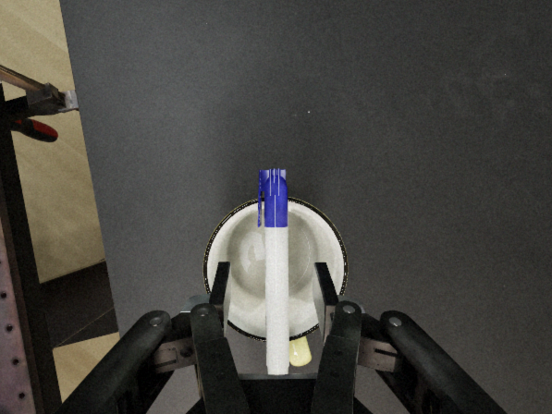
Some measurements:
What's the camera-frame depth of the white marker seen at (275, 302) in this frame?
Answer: Measured from the camera, the white marker seen at (275, 302) is 20.7 cm away.
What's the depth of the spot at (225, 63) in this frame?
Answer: Measured from the camera, the spot at (225, 63) is 30.4 cm away.
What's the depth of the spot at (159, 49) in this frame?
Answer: Measured from the camera, the spot at (159, 49) is 30.1 cm away.
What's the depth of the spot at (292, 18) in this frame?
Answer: Measured from the camera, the spot at (292, 18) is 30.6 cm away.
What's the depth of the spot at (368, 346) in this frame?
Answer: Measured from the camera, the spot at (368, 346) is 14.0 cm away.
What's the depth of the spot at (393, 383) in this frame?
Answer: Measured from the camera, the spot at (393, 383) is 13.8 cm away.
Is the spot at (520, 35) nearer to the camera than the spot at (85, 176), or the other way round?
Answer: From the camera's viewpoint, the closer of the spot at (85, 176) and the spot at (520, 35) is the spot at (520, 35).
